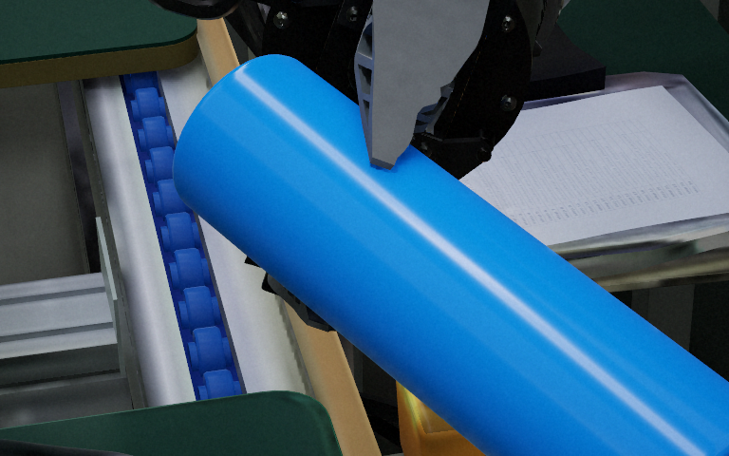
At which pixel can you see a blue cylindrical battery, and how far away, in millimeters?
(480, 313), 371 millimeters

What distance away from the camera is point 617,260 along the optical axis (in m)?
1.074

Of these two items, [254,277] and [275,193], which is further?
[254,277]

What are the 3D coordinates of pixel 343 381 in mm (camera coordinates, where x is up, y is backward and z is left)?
(-72, -912, 10)

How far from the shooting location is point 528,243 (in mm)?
384

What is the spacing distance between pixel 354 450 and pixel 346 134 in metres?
0.482

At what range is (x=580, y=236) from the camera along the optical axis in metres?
1.066

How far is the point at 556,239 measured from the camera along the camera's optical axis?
106.3cm

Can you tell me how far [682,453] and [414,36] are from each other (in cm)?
11.4

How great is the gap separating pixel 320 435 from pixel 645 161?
1.138 ft

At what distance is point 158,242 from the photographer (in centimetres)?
107.7

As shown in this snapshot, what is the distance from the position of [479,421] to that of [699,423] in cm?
4.4

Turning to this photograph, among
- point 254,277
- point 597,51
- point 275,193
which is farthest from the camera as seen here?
point 597,51

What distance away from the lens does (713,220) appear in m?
1.089

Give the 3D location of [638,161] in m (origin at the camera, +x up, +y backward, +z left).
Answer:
(0.039, -1.136, -0.159)

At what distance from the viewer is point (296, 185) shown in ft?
1.297

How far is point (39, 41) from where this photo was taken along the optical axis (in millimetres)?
1206

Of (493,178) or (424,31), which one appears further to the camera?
(493,178)
